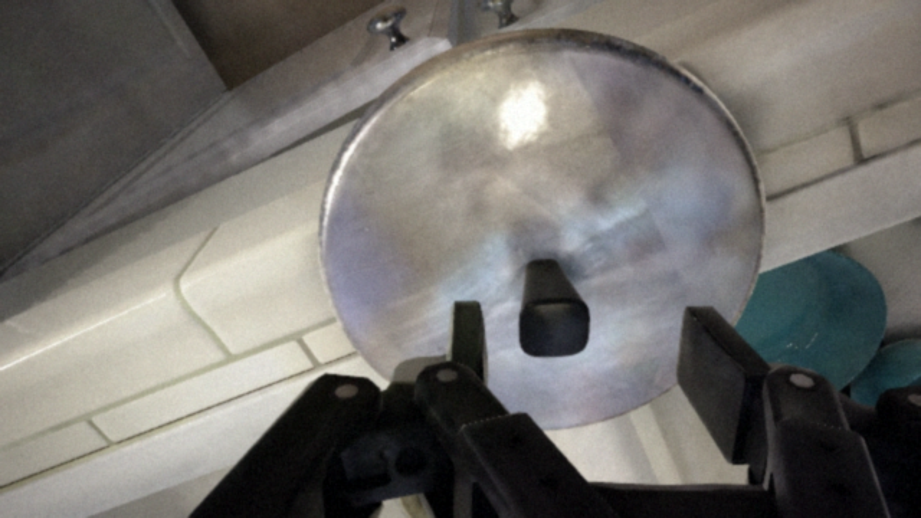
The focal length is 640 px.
Q: how far are the fingertips from the surface at (x=33, y=392)?
a) 16 centimeters
b) 24 centimeters
c) 38 centimeters
=> b) 24 centimeters
Gripper tips nearest to the surface at (x=793, y=287) or the surface at (x=264, y=348)?
a) the surface at (x=264, y=348)
b) the surface at (x=793, y=287)
=> a) the surface at (x=264, y=348)
